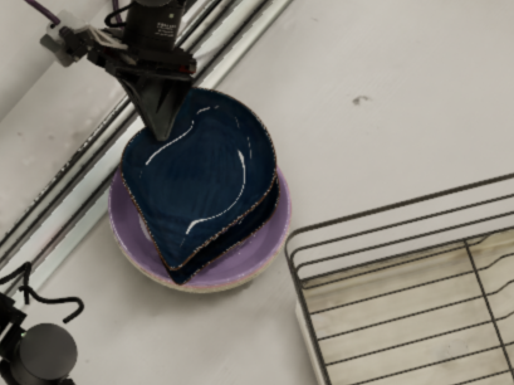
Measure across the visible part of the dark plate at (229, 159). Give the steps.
Physical size ≈ 16.9 cm
Edges: (140, 213), (260, 118)
Size in the image = √((260 - 140)² + (213 - 118)²) = 153 px
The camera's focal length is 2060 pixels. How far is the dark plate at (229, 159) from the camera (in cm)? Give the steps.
Distance = focal length · physical size / size in the image = 2060 · 16.9 / 153 = 227.5 cm
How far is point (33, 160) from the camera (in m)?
2.324
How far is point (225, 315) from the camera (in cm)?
226.7
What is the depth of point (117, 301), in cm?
226.7
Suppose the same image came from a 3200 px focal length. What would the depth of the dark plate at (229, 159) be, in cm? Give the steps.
Distance = focal length · physical size / size in the image = 3200 · 16.9 / 153 = 353.5 cm
